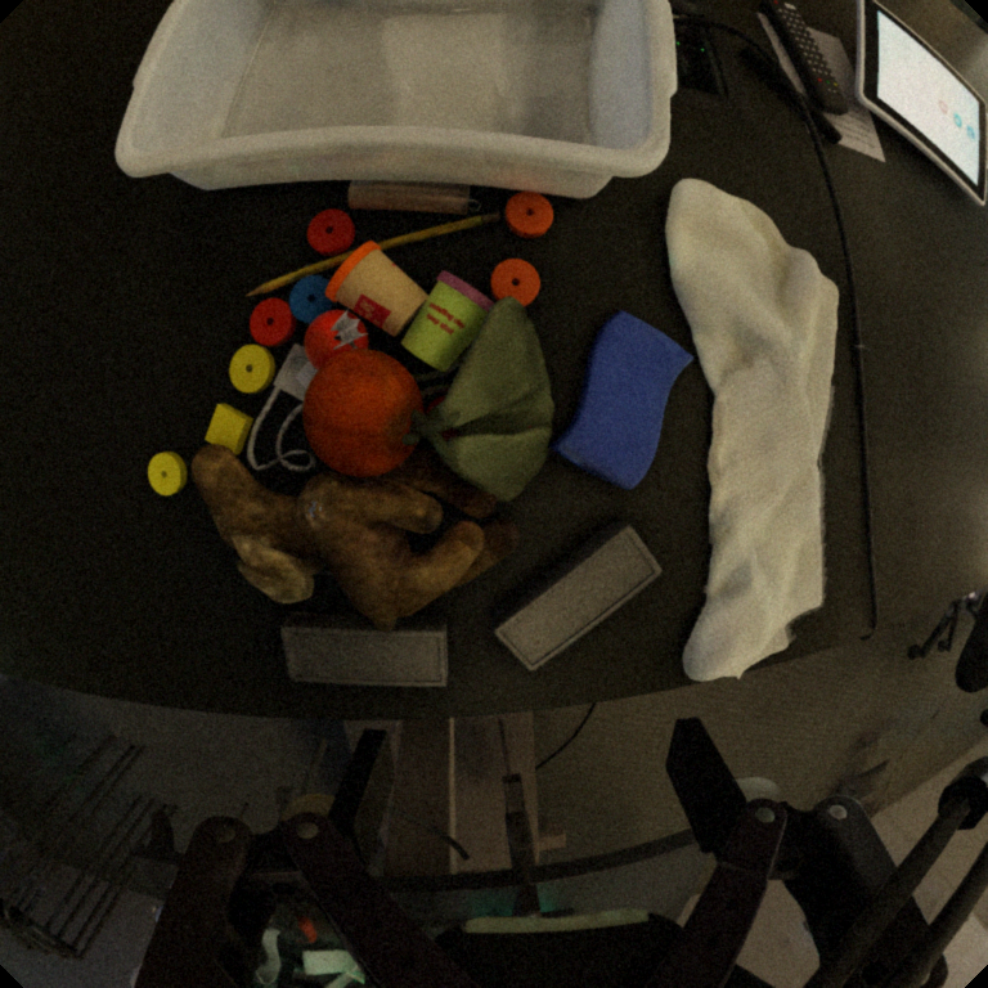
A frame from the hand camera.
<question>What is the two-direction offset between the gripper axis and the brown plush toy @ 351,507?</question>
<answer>left by 10.0 cm, up by 3.7 cm</answer>
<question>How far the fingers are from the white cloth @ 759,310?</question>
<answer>32.3 cm</answer>
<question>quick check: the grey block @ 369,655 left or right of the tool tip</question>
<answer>left</answer>
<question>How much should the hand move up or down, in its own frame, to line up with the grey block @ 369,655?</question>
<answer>down by 8.2 cm</answer>
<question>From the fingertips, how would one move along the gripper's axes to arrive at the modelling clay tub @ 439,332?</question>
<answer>left by 4.5 cm, up by 14.4 cm, forward by 17.2 cm</answer>
